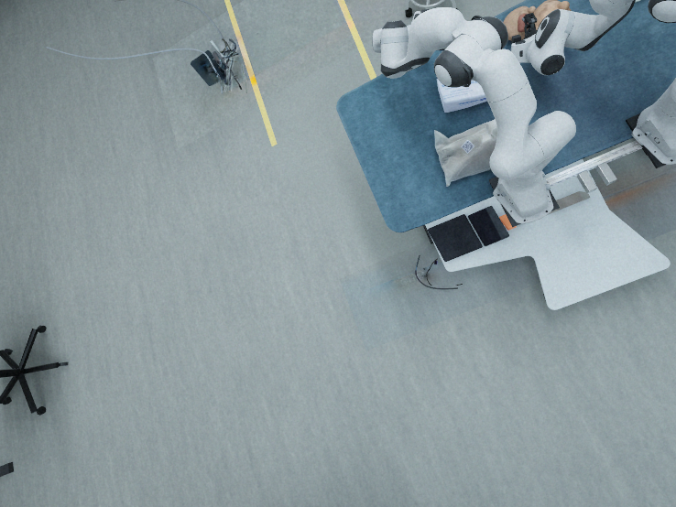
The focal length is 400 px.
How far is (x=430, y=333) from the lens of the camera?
223.3 centimetres

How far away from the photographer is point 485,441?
2.061 m

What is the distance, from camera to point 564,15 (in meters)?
1.229

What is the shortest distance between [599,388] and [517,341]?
40.6 centimetres

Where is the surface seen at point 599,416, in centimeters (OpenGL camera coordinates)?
(124.4, -77.8, -193.8)

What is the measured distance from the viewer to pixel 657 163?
1390 millimetres

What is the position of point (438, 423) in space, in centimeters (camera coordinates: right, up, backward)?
(52.8, -89.7, -214.0)

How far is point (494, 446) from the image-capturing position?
204.5 cm

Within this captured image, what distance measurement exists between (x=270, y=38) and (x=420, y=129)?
72.12 inches

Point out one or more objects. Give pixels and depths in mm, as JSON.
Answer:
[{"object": "stool", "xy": [408, 14], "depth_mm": 2587}, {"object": "black square slab", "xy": [452, 236], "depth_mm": 2095}]

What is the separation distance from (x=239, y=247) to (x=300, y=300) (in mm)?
576

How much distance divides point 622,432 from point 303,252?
73.81 inches

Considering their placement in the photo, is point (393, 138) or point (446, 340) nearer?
point (393, 138)

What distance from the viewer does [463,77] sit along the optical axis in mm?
1098

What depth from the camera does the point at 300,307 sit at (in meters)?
2.485

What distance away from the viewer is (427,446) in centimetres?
213.6

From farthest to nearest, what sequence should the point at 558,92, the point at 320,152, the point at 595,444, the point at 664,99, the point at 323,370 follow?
the point at 320,152, the point at 323,370, the point at 595,444, the point at 558,92, the point at 664,99

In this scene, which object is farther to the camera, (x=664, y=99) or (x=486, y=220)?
(x=486, y=220)
